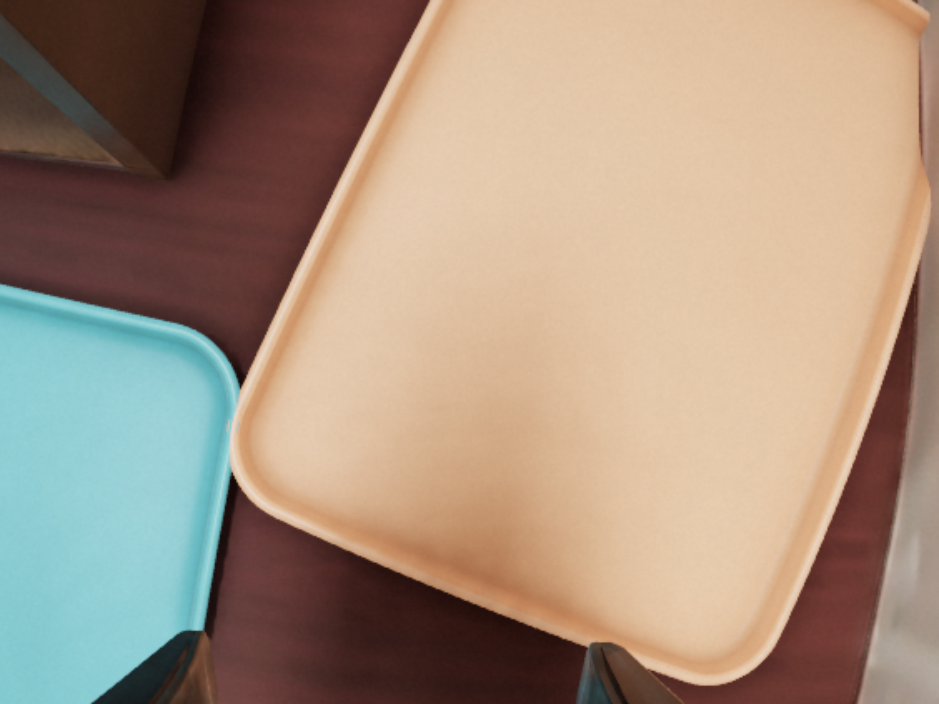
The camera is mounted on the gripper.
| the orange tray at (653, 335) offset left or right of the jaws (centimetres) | 8.8 right |
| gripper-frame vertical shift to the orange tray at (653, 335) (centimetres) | 3.6 down |
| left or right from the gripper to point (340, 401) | left |
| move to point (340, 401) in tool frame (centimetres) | 2.2 left, 5.3 down, 18.2 forward |
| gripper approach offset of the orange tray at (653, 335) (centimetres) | 19.8 |
